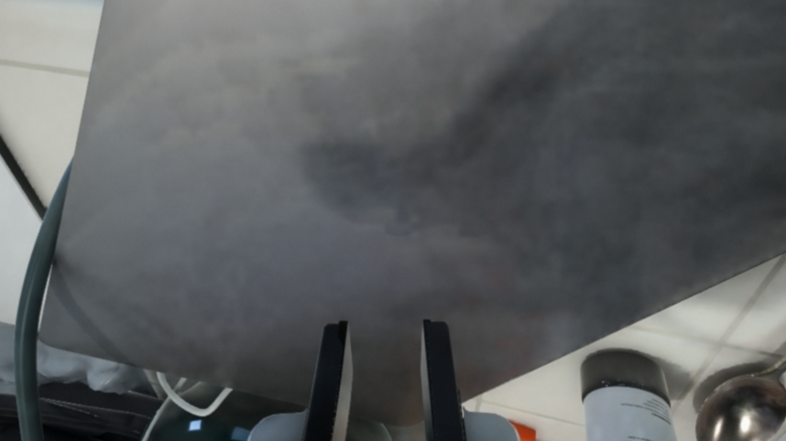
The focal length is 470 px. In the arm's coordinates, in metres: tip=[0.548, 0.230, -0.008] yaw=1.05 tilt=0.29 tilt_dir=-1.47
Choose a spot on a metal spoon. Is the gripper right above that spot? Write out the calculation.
Metal spoon: pixel (736, 402)
Going straight down, the gripper lands at: (421, 224)
Offset right in the image: about 0.174 m
Offset up in the image: about -0.139 m
Image right, in the arm's axes = (cos(yaw), sin(yaw)) = (cos(1.05), sin(1.05)) = (0.498, 0.867)
Image up, in the arm's axes = (-sin(yaw), cos(yaw)) = (-0.867, 0.498)
Move = offset right * image right + offset up * image up = 0.174 * (0.498, 0.867) + (-0.139) * (-0.867, 0.498) = (0.207, 0.082) m
New position = tip + move = (0.548, 0.230) + (0.207, 0.082) = (0.755, 0.312) m
Length of the move = sqrt(0.207^2 + 0.082^2) = 0.223 m
Lined up (within 0.02 m)? 0.223 >= 0.02, so no
